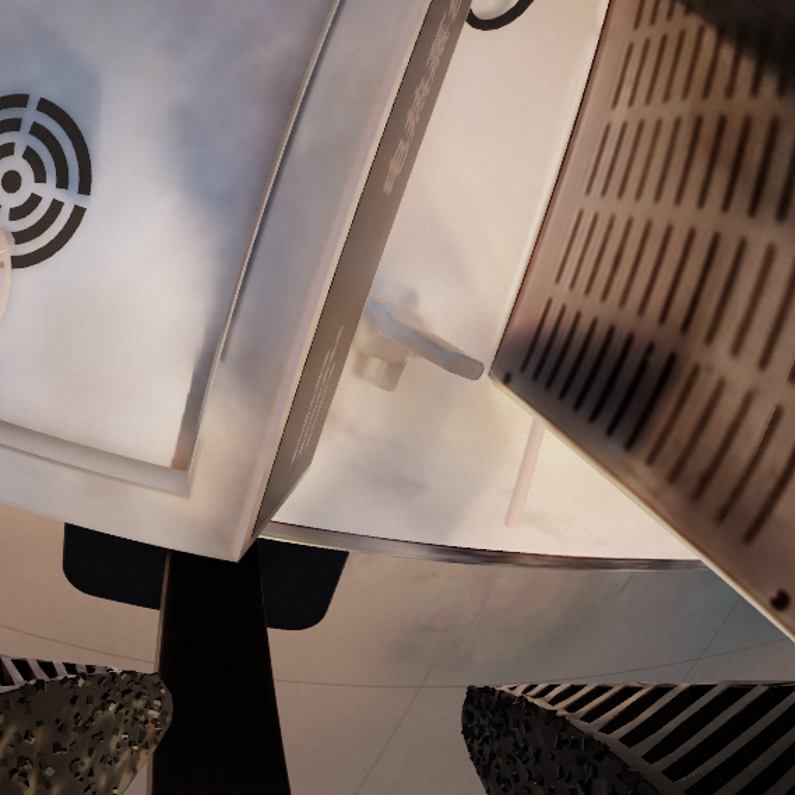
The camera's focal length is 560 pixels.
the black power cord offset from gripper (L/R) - 0.077 metres right
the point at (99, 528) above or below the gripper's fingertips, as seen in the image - above
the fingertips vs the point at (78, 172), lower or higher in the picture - lower
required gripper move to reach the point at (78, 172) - 0.109 metres left, 0.125 metres up and 0.113 metres forward
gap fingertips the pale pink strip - 0.394 metres
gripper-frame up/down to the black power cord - 0.271 metres up
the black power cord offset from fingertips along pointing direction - 0.221 metres
